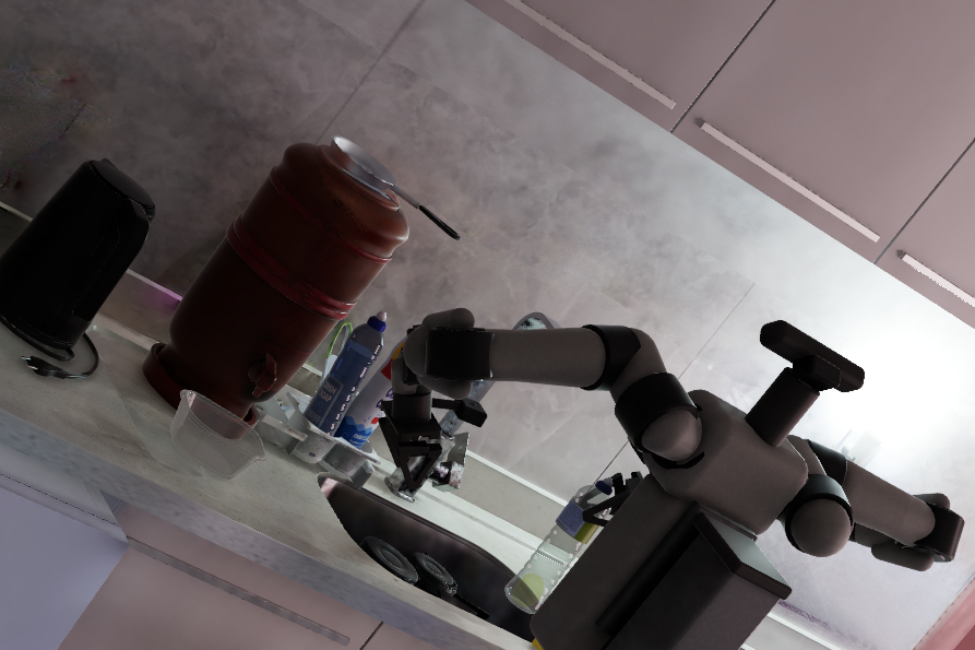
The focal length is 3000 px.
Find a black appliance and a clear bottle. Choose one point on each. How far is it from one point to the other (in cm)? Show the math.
Black appliance: at (66, 256), depth: about 412.6 cm
Clear bottle: at (531, 598), depth: about 451.2 cm
Offset across the image: about 82.0 cm
Depth offset = 451.2 - 412.6 = 38.6 cm
Straight-line distance = sqrt(offset across the image^2 + depth offset^2) = sqrt(82.0^2 + 38.6^2) = 90.6 cm
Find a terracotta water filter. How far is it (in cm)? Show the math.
Location: (242, 354)
Edge pixels: (187, 288), (296, 372)
Size in the image = sqrt((296 - 187)^2 + (372 - 288)^2) = 138 px
True size: about 20.0 cm
Depth = focal length * true size / size in the image = 3000 * 20.0 / 138 = 434.8 cm
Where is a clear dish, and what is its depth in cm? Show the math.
Location: (209, 434)
Edge pixels: (175, 414), (256, 464)
Size in the image = sqrt((256 - 175)^2 + (464 - 414)^2) = 95 px
True size: about 13.3 cm
Depth = focal length * true size / size in the image = 3000 * 13.3 / 95 = 420.0 cm
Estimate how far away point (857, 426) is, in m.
5.13
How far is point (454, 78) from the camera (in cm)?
447.8
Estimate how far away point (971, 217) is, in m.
4.54
